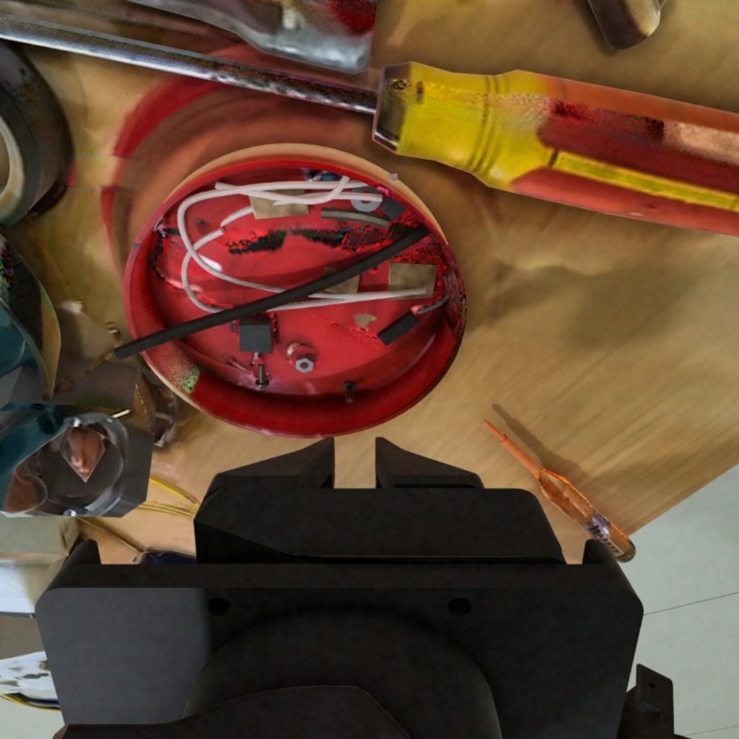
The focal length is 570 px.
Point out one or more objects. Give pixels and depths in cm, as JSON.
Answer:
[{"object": "small dark grey block", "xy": [393, 331], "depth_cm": 21.2}, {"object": "yellow red screwdriver", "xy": [605, 124], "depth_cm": 14.4}, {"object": "black wire sleeve", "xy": [219, 317], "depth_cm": 19.1}, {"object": "white wires", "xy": [342, 183], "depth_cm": 17.0}]

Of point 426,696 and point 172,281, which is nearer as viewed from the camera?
point 426,696

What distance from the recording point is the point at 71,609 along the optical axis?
95 millimetres

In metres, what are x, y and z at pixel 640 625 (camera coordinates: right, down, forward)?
(0.046, 0.043, 0.097)

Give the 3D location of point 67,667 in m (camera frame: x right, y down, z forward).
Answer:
(-0.053, 0.052, 0.100)

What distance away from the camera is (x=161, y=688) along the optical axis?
4.01 inches

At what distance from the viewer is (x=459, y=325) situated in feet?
0.636

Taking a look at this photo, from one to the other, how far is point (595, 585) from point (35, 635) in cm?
34.8

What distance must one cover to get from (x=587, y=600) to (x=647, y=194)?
4.32 inches

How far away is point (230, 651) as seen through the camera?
0.095m

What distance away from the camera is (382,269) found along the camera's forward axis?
0.648 ft

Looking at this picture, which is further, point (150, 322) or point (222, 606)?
point (150, 322)

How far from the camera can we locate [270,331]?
0.681 ft

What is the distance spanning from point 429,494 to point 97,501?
157 millimetres

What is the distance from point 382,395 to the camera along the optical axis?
230 mm

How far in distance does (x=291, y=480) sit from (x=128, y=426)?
0.109m

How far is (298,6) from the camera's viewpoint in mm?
135

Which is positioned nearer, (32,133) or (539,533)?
(539,533)
